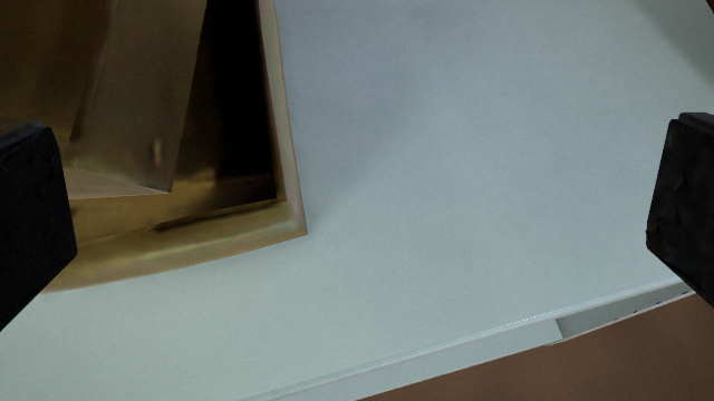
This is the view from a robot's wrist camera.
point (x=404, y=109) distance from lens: 44.3cm.
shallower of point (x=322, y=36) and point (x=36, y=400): Point (x=36, y=400).
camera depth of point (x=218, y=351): 37.7cm.
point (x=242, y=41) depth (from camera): 45.2cm.
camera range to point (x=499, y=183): 42.1cm.
